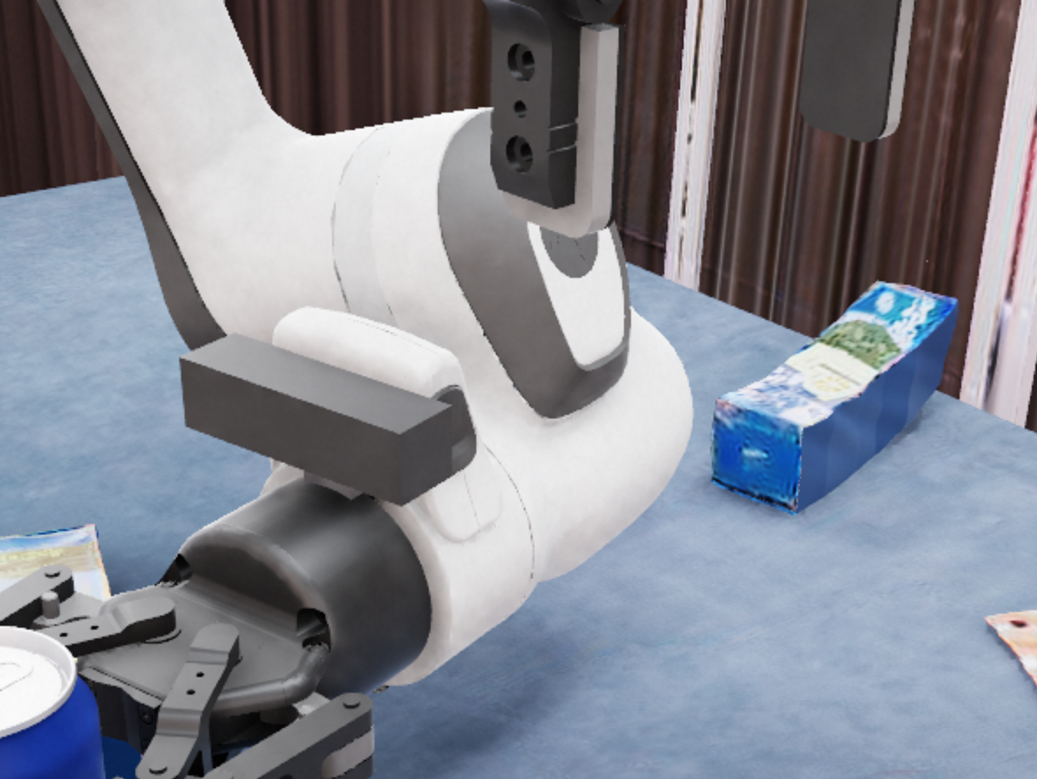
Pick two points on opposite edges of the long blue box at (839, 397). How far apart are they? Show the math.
Physical size ≈ 7.0 cm
Endpoints: (803, 347), (878, 451)
Size in the image = √((878 − 803)² + (451 − 347)²) = 128 px
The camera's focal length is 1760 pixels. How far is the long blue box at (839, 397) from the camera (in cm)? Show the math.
Distance from the camera = focal length × physical size ÷ size in the image = 1760 × 7.0 ÷ 128 = 96.2 cm
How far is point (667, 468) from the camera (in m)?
0.70
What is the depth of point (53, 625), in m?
0.56
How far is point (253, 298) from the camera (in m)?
0.65
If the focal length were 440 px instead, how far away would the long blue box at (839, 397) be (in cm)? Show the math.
Distance from the camera = focal length × physical size ÷ size in the image = 440 × 7.0 ÷ 128 = 24.1 cm
